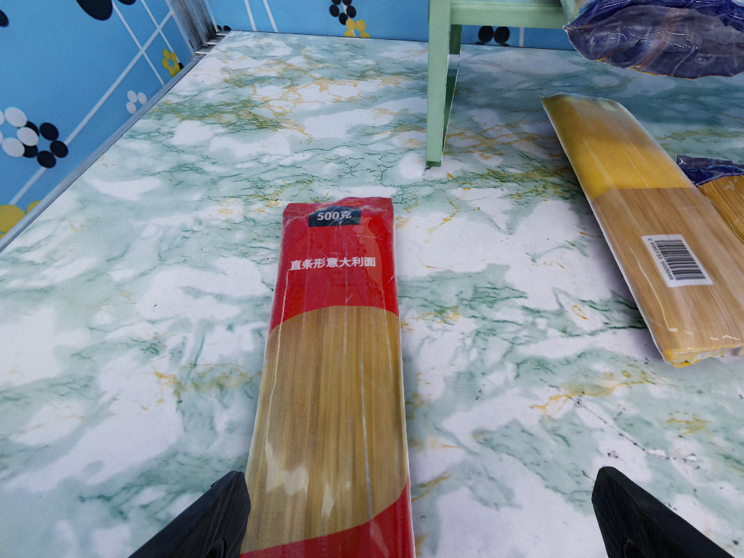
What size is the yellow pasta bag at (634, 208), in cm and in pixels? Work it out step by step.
Real size ≈ 24.3 cm
Edge pixels: (551, 95), (743, 355)
Apparent size = √((743 − 551)² + (355 − 95)²) = 323 px
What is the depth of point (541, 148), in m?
0.327
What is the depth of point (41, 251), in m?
0.271
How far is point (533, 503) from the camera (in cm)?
17.2
